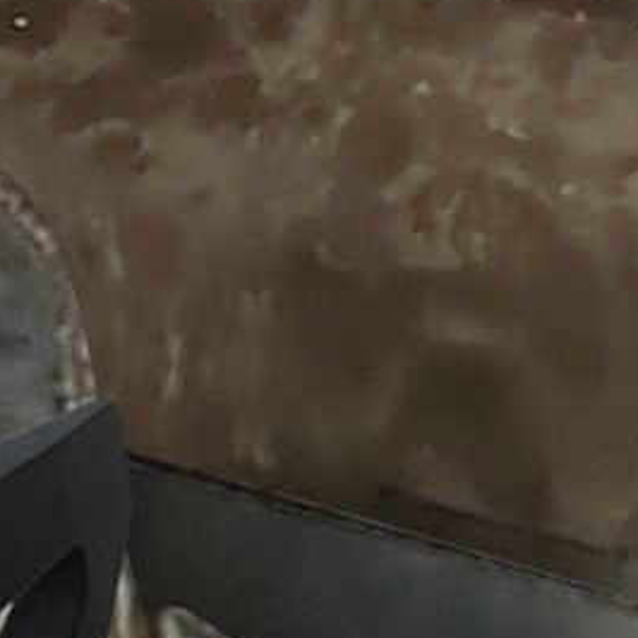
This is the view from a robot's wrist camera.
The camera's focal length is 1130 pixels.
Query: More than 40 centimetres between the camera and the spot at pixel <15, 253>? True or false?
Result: False.
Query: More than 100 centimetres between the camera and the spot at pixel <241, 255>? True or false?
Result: False.
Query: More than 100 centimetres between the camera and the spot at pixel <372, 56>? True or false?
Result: False.
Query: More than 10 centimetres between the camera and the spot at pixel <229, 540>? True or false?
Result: True.
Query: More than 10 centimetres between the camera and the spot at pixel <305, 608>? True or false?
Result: True.
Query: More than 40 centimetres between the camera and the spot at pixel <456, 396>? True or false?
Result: True.
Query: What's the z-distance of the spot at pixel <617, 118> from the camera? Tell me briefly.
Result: It's roughly 58.4 centimetres from the lens.
